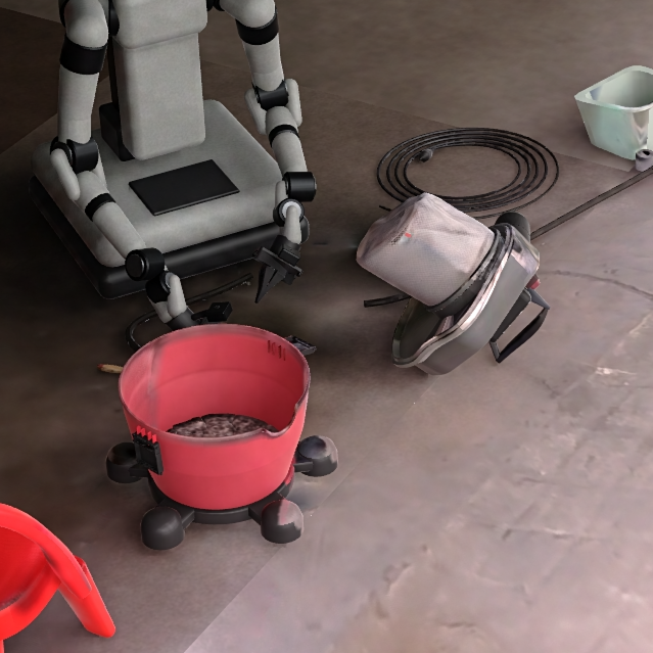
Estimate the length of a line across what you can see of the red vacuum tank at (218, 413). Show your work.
Real size ≈ 38.9 cm
Edges: (214, 324), (225, 524)
Apparent size = √((225 − 214)² + (524 − 324)²) = 200 px
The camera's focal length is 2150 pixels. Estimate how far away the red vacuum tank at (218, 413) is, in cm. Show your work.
Depth = focal length × real size / apparent size = 2150 × 38.9 / 200 = 418.2 cm
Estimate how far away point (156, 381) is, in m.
4.057
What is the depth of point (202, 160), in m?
4.707
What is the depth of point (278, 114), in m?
4.607
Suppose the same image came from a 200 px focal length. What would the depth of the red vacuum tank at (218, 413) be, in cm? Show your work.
Depth = focal length × real size / apparent size = 200 × 38.9 / 200 = 38.9 cm
